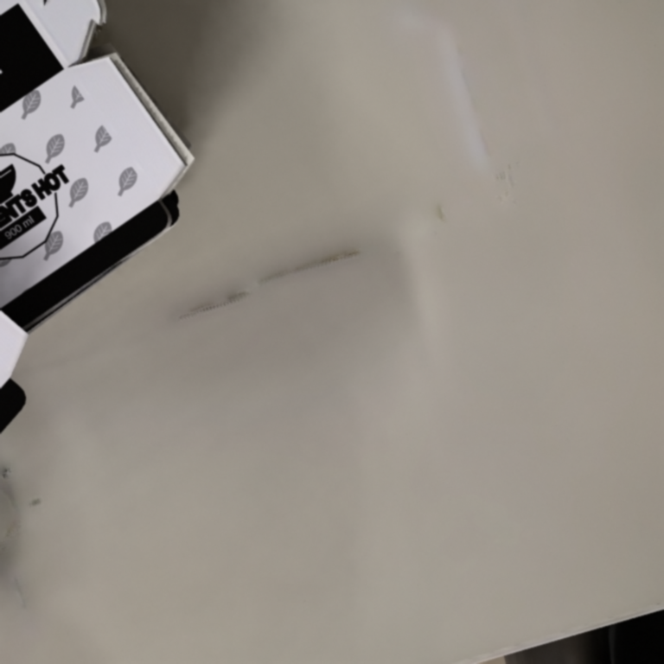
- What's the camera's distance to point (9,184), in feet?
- 4.0 feet
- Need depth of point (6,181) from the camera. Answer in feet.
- 4.0 feet
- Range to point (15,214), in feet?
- 4.0 feet
